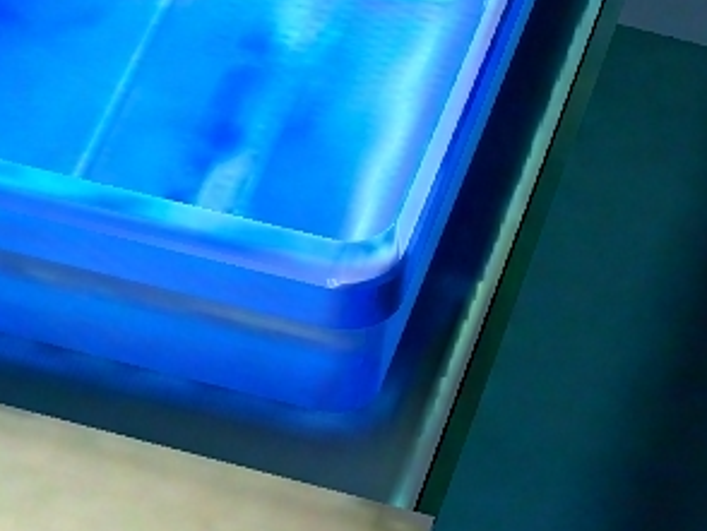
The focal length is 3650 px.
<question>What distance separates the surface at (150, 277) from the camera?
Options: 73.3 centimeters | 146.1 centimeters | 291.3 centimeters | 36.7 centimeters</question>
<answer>73.3 centimeters</answer>
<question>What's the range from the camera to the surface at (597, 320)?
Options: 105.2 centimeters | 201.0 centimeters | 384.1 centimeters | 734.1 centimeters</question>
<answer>201.0 centimeters</answer>
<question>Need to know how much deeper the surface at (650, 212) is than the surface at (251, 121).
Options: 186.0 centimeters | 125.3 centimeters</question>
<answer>125.3 centimeters</answer>
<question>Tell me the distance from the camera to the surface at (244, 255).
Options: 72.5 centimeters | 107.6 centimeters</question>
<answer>72.5 centimeters</answer>
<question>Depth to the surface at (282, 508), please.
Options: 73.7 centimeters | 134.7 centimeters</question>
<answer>73.7 centimeters</answer>
